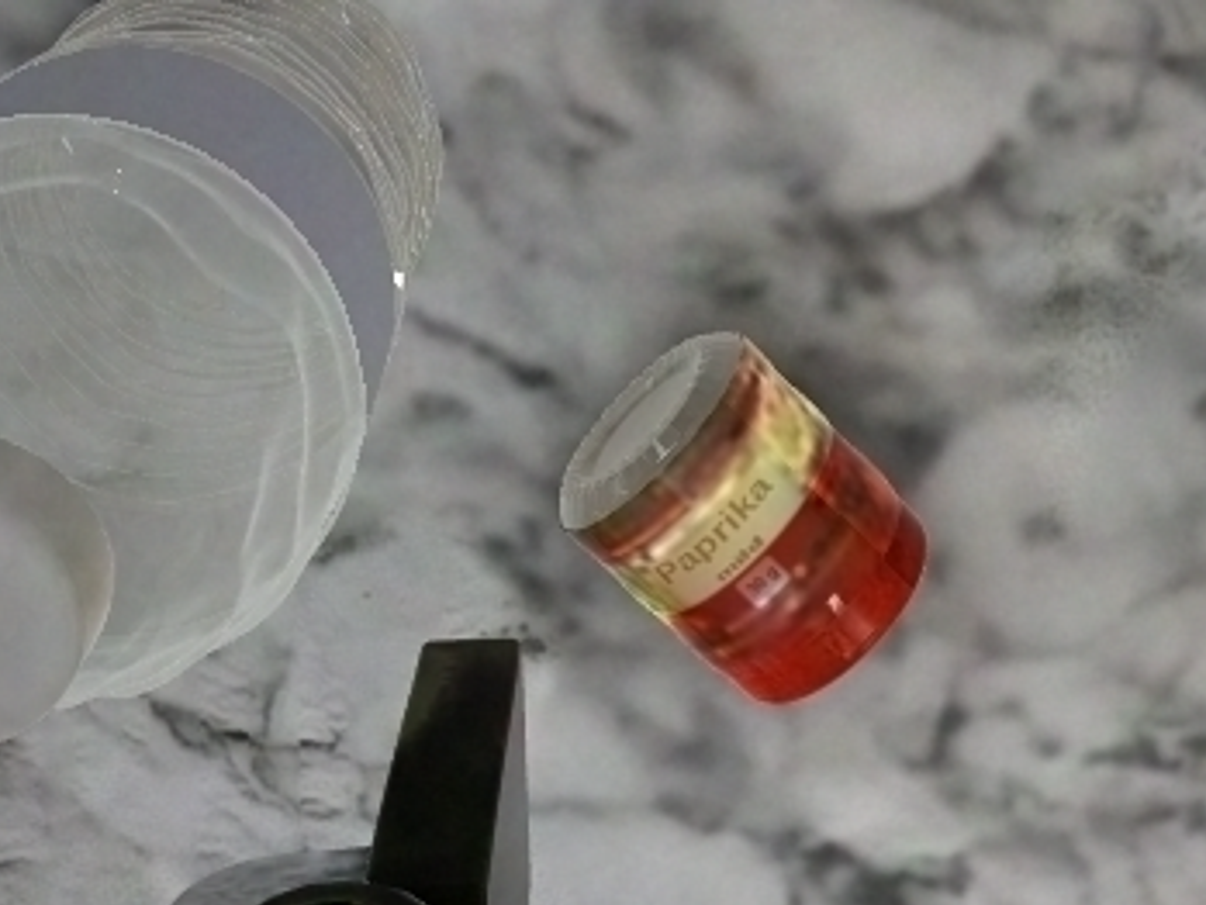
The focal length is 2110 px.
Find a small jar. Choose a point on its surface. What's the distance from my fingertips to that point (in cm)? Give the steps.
Where the fingertips would meet: pixel (1058, 673), depth ~ 16.9 cm
Small jar: pixel (682, 523), depth ~ 34.7 cm
Ahead = object depth - fingertip depth = 34.7 - 16.9 = 17.8 cm
Right of the fingertips ~ -3.2 cm
Down from the fingertips ~ -1.5 cm
Straight-line distance = sqrt(ahead**2 + right**2 + down**2) = sqrt(17.8**2 + (-3.2)**2 + (-1.5)**2) = 18.1 cm
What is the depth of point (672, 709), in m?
0.411
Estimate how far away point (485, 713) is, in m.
0.139
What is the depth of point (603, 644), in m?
0.404
